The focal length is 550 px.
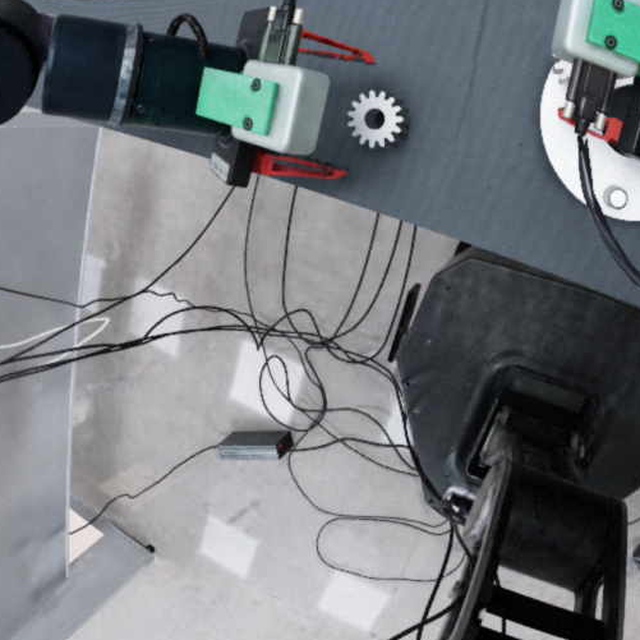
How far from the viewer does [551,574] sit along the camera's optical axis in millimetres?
568

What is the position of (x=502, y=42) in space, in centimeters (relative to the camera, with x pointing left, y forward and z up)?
(-13.6, 34.8, 19.3)

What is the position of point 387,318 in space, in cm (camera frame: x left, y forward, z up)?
(-17.2, 140.6, 0.2)

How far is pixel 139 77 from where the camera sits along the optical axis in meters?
0.264

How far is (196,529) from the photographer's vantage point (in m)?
1.909

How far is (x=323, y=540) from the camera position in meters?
1.691

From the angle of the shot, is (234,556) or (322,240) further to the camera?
(234,556)

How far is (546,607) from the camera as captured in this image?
0.455m

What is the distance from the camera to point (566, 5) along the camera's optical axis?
0.215 meters

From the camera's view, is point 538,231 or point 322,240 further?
point 322,240

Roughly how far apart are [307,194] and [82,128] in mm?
591

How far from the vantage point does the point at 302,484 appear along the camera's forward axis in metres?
1.659

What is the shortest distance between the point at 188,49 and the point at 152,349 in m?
1.563

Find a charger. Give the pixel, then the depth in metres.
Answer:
(234, 447), 1.598 metres

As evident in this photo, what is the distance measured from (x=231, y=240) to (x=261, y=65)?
50.70 inches

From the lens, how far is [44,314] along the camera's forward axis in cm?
116.8

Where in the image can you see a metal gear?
(380,104)

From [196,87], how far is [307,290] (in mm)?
1195

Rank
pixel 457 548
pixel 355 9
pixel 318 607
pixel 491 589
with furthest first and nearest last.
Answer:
pixel 318 607
pixel 457 548
pixel 491 589
pixel 355 9
